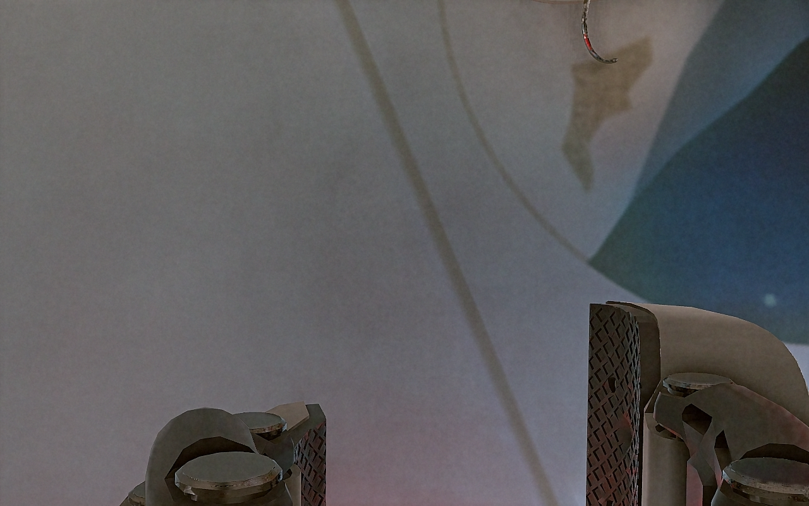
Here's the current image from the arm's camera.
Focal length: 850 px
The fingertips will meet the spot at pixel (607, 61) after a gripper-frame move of 2.1 inches right, 3.2 inches up and 4.7 inches forward.
